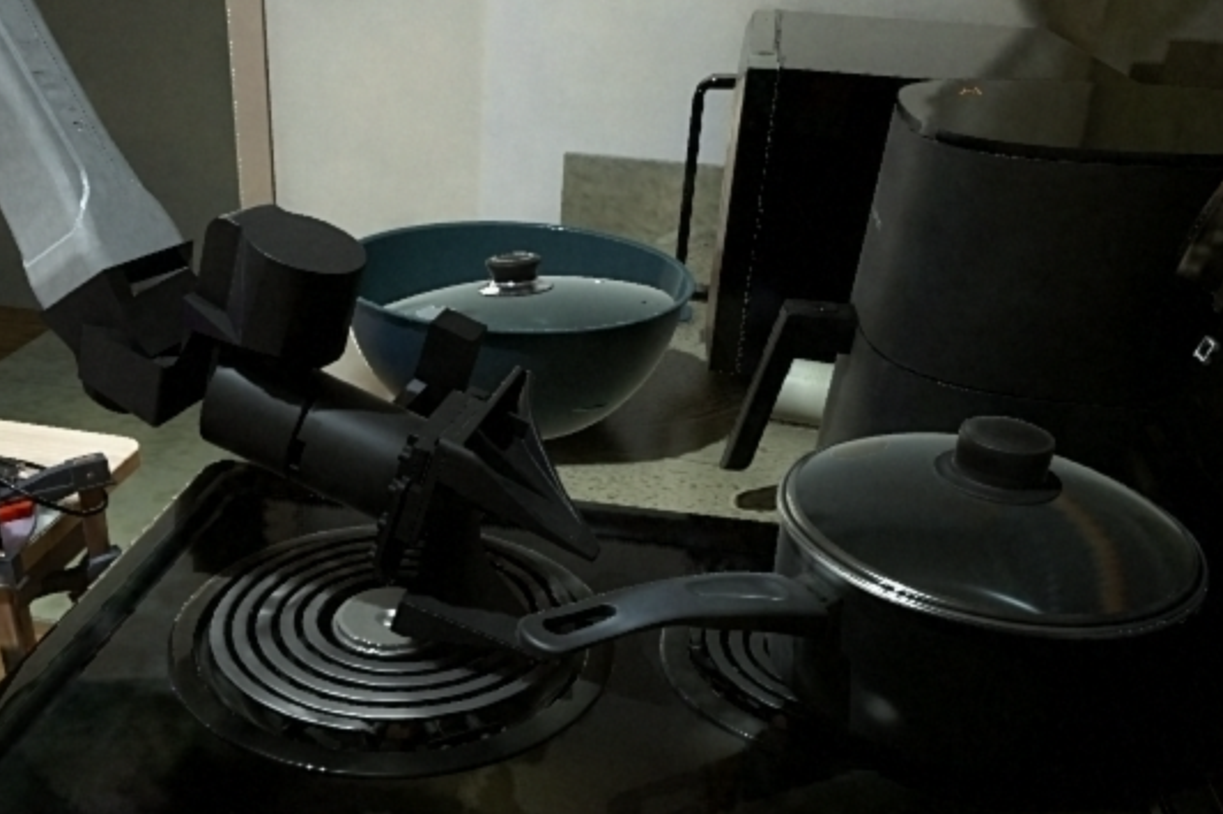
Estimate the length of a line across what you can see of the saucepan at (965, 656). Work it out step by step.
True size ≈ 24.4 cm
Edge pixels: (616, 591), (1155, 692)
Size in the image = √((1155 - 616)² + (692 - 591)²) = 548 px
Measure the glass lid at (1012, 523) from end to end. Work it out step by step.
True size ≈ 19.1 cm
Edge pixels: (789, 468), (1208, 573)
Size in the image = √((1208 - 789)² + (573 - 468)²) = 432 px
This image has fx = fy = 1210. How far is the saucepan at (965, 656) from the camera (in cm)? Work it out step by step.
Depth = focal length · true size / size in the image = 1210 · 24.4 / 548 = 53.9 cm
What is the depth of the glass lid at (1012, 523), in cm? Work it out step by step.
Depth = focal length · true size / size in the image = 1210 · 19.1 / 432 = 53.5 cm
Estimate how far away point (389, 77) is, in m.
1.51
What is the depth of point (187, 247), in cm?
62.3
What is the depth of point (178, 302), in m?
0.61
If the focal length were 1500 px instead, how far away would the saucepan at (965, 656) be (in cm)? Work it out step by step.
Depth = focal length · true size / size in the image = 1500 · 24.4 / 548 = 66.8 cm
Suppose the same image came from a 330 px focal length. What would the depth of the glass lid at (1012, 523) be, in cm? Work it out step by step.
Depth = focal length · true size / size in the image = 330 · 19.1 / 432 = 14.6 cm
